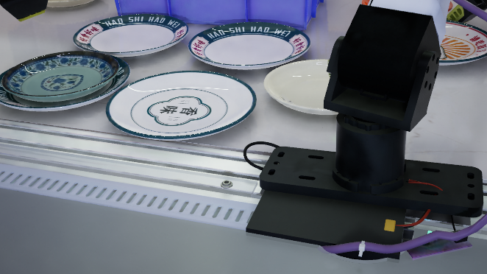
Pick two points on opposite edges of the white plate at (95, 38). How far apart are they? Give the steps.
Real size ≈ 18.0 cm
Edge pixels: (72, 41), (188, 29)
Apparent size = √((188 - 72)² + (41 - 29)²) = 117 px
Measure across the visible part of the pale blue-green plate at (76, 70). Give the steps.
Real size ≈ 15.1 cm
Edge pixels: (1, 85), (119, 68)
Apparent size = √((119 - 1)² + (85 - 68)²) = 119 px
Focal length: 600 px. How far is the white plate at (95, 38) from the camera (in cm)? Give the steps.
Depth = focal length · real size / apparent size = 600 · 18.0 / 117 = 92.3 cm
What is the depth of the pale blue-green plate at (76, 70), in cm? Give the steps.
Depth = focal length · real size / apparent size = 600 · 15.1 / 119 = 76.1 cm
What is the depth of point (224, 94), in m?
0.76
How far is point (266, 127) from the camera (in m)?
0.70
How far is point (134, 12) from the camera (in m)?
1.06
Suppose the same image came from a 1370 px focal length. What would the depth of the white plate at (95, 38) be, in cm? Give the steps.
Depth = focal length · real size / apparent size = 1370 · 18.0 / 117 = 210.8 cm
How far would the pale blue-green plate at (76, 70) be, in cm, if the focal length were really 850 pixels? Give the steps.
Depth = focal length · real size / apparent size = 850 · 15.1 / 119 = 107.9 cm
